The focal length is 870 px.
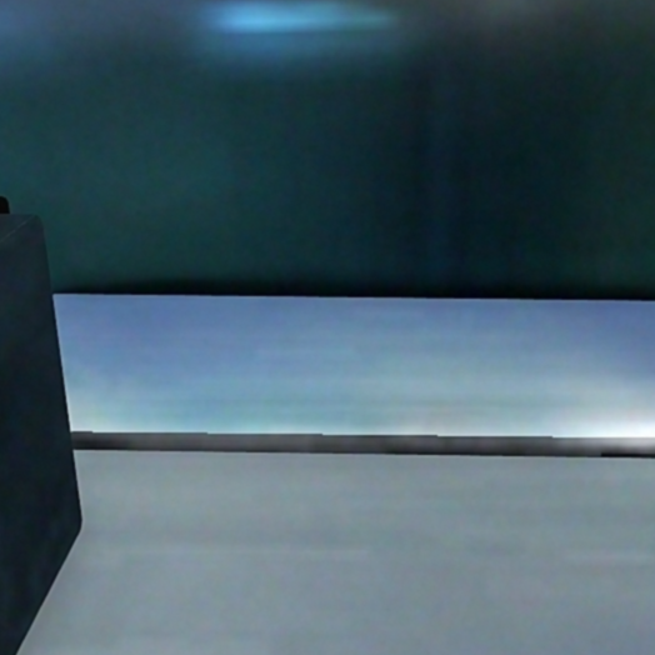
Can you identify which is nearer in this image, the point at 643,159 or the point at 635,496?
the point at 635,496

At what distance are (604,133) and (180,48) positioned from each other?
5.2 cm

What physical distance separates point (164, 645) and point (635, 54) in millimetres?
80

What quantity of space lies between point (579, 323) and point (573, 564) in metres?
0.040

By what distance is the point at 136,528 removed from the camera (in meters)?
0.079

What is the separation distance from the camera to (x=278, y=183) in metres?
0.109

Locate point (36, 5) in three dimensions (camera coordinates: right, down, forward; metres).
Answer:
(-0.034, -0.037, 0.101)

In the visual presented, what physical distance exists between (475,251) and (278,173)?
2.7 cm

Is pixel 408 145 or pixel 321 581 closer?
pixel 321 581

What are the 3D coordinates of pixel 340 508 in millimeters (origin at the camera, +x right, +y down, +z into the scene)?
(1, 17, 81)

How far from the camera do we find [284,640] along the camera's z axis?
0.221 ft

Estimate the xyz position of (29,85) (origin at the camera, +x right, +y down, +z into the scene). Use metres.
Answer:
(-0.036, -0.029, 0.105)

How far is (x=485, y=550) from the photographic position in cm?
7.6

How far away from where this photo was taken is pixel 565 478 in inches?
3.31

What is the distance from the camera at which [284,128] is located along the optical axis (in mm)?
106

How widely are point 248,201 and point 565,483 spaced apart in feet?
0.173

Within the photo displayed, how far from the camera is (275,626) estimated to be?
69 mm

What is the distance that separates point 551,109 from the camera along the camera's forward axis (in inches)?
4.04

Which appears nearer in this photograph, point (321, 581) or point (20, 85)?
point (321, 581)

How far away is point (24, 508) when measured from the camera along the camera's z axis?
0.064 metres

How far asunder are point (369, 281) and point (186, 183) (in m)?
0.027
